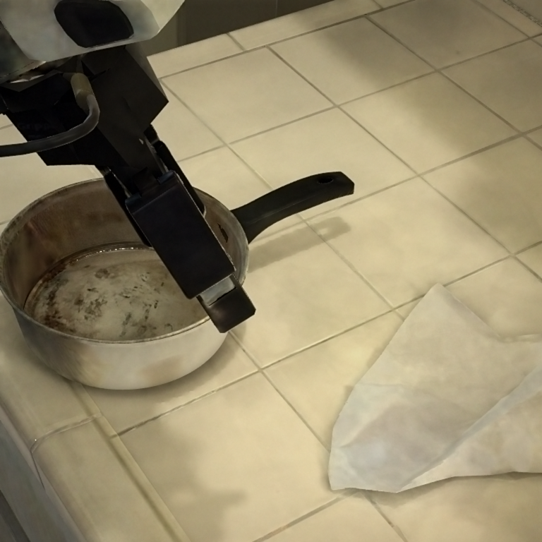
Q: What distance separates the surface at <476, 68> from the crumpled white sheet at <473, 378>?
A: about 38.2 centimetres
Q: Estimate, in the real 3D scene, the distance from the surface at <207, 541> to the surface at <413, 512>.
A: about 12.3 centimetres
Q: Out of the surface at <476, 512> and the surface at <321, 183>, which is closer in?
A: the surface at <476, 512>
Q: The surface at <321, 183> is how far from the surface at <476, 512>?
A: about 26.3 centimetres
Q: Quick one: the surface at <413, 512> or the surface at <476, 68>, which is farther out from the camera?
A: the surface at <476, 68>
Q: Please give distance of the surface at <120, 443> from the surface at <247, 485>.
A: about 8.4 centimetres
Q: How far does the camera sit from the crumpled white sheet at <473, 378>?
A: about 77.0 centimetres
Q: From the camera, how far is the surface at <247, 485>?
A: about 70.4 centimetres
